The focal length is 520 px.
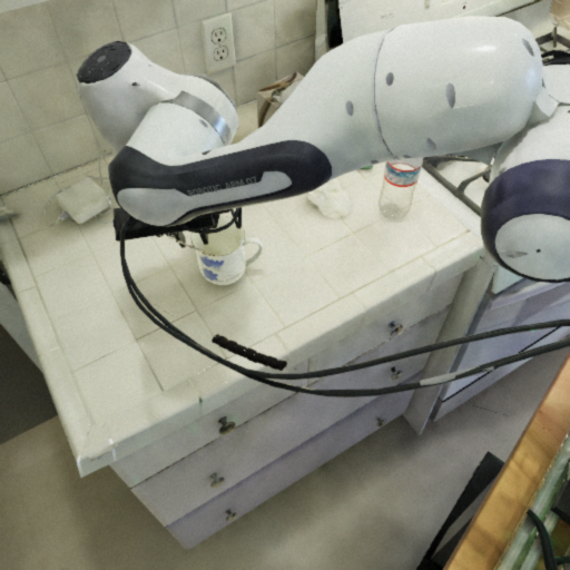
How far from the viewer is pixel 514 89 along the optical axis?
0.38 meters

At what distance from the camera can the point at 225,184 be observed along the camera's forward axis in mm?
491

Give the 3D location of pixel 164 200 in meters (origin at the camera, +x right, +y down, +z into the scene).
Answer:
(-0.123, -0.086, 0.533)

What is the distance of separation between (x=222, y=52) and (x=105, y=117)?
61.3cm

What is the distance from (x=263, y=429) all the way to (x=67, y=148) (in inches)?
27.79

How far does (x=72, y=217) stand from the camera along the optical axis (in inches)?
40.11

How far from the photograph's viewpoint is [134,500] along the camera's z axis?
1.59 metres

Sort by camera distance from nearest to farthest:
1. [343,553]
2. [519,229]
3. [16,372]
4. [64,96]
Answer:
[519,229] → [64,96] → [343,553] → [16,372]

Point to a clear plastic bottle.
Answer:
(396, 206)

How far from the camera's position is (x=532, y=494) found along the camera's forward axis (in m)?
0.82

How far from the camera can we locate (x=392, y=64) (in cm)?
40.5

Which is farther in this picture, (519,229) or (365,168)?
(365,168)

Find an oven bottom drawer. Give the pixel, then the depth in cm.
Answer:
[477, 386], 155.6 cm

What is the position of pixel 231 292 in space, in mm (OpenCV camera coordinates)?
(-96, 13, 927)

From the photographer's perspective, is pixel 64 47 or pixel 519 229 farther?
pixel 64 47

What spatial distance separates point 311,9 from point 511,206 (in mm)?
971

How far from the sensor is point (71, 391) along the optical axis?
819mm

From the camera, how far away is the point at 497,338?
4.305 feet

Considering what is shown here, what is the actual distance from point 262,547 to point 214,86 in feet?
4.44

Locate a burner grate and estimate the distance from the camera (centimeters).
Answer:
(453,189), 106.8 centimeters
